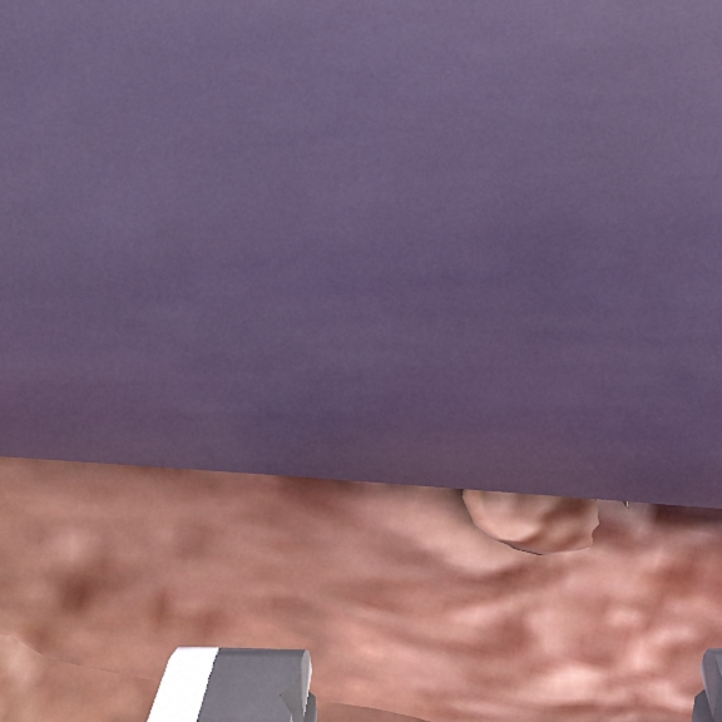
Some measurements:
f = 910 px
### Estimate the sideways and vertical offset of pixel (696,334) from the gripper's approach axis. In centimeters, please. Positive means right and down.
[2.1, -3.9]

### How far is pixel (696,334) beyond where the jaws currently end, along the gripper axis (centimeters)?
1.4

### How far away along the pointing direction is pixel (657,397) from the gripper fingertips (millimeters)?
13

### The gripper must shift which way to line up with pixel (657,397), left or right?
right

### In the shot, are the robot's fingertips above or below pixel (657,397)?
below

